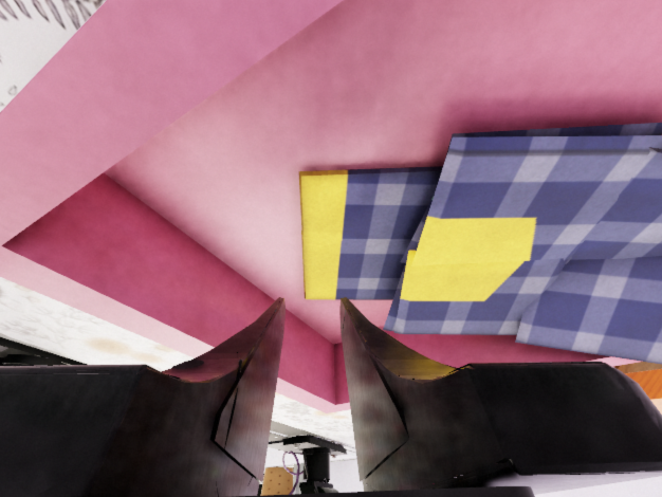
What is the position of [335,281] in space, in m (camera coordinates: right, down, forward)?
(0.003, 0.024, 0.213)

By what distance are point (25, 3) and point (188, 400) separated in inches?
5.80

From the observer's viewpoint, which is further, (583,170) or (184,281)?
(184,281)

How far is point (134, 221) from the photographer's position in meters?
0.153

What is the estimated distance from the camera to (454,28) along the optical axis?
10.7 cm

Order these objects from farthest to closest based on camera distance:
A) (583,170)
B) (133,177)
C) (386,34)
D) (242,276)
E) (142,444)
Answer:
1. (242,276)
2. (133,177)
3. (583,170)
4. (386,34)
5. (142,444)

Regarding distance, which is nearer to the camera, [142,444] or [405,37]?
[142,444]

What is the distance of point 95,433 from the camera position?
28 mm

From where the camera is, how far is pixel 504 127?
13.5 cm

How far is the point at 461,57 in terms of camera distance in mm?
114

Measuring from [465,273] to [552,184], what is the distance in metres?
0.065

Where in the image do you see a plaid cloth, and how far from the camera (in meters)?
(581, 245), 0.164 meters

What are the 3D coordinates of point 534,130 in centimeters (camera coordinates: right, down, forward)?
(8.7, -5.0, 12.8)

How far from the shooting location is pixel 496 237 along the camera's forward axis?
15.6 centimetres

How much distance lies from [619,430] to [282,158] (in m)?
0.140

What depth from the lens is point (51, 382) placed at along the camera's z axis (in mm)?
31

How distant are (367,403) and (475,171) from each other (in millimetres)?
101

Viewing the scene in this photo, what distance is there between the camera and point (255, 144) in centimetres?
13.8
